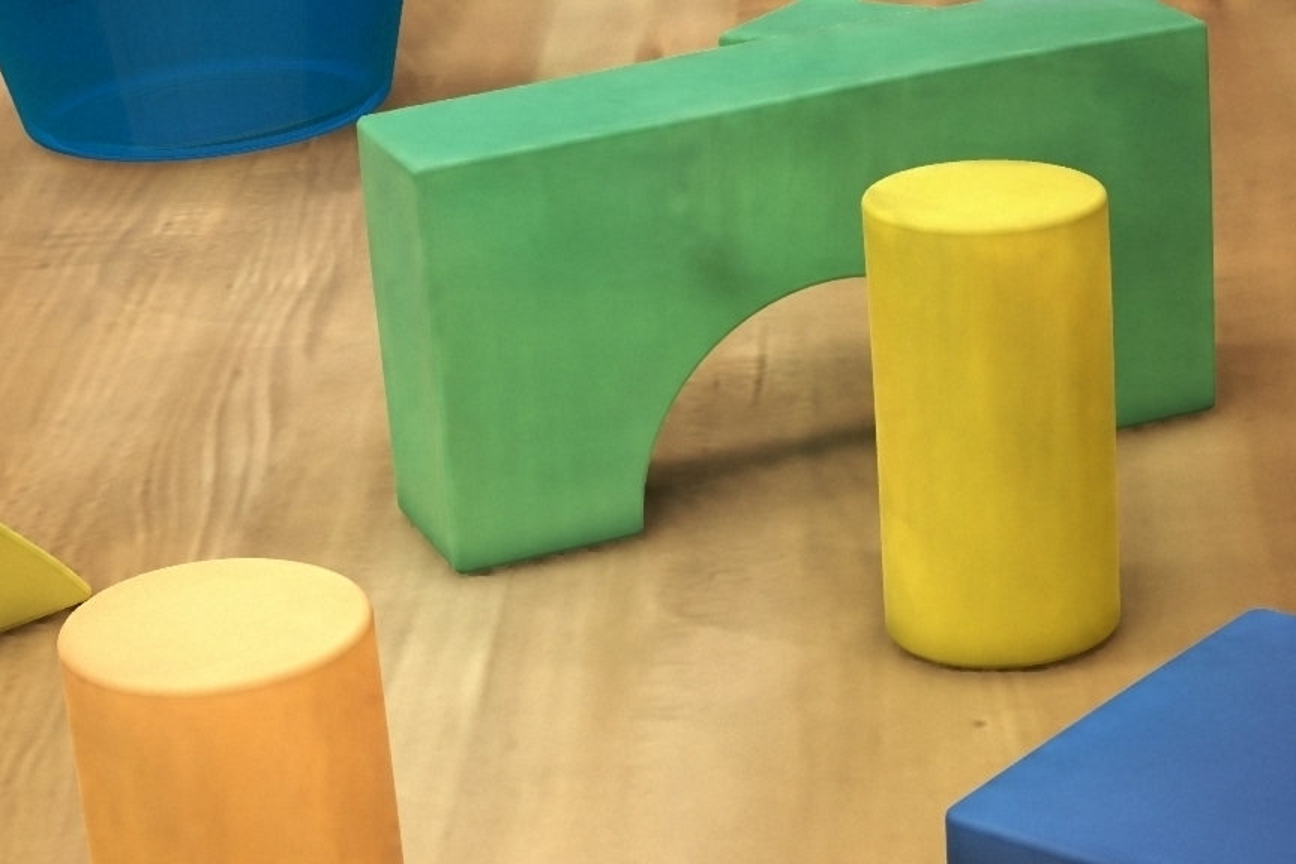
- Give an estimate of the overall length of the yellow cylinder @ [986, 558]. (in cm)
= 8.2
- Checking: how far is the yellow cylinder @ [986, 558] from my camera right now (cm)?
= 58.2
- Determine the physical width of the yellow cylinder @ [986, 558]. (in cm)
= 3.8
